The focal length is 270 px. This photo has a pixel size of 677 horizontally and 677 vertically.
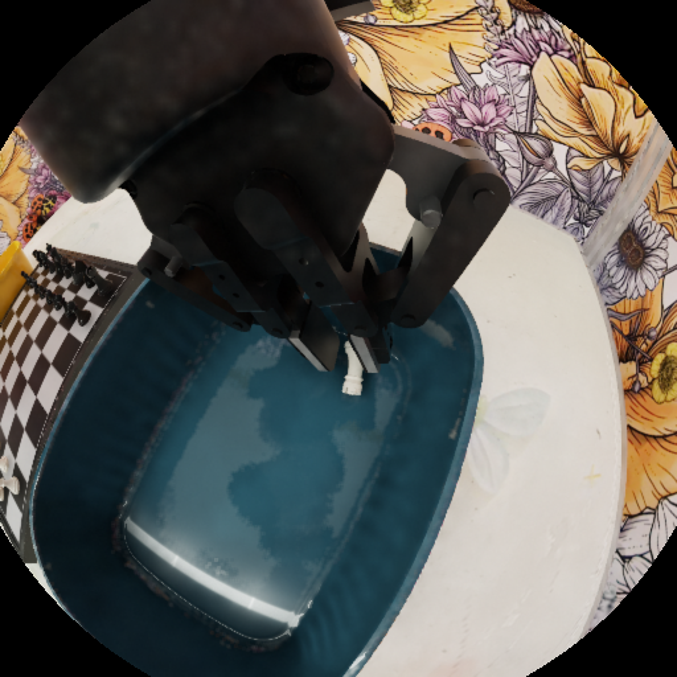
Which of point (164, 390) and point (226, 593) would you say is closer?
point (226, 593)

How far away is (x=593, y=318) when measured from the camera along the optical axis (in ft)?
0.610

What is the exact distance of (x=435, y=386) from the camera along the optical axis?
0.402 feet

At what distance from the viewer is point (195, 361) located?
0.156 metres

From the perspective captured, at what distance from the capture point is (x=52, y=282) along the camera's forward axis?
191 mm

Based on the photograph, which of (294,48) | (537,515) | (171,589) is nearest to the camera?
(294,48)

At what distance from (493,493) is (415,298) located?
0.133 meters

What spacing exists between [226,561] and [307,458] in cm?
7.9

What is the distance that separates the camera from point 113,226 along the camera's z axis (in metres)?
0.260

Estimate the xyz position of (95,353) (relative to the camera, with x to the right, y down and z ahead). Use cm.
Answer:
(-11.7, 0.7, 9.1)

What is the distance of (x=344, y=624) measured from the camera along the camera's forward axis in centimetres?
6.0

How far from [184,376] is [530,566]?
0.258 metres

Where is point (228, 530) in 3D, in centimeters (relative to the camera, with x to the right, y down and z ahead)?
(-5.9, 10.4, 10.9)

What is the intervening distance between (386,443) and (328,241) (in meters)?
0.111

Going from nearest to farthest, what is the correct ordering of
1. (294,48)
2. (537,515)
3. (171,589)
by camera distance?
(294,48)
(171,589)
(537,515)

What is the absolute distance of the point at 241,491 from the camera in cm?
12.1

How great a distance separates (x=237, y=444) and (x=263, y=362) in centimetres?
5.2

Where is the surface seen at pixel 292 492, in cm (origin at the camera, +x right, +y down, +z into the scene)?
(-2.4, 8.1, 12.2)

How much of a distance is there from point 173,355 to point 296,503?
0.111m

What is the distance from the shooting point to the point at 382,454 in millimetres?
132

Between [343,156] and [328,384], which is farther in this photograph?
[328,384]

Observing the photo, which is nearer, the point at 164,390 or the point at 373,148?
the point at 373,148

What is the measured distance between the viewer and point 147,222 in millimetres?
66
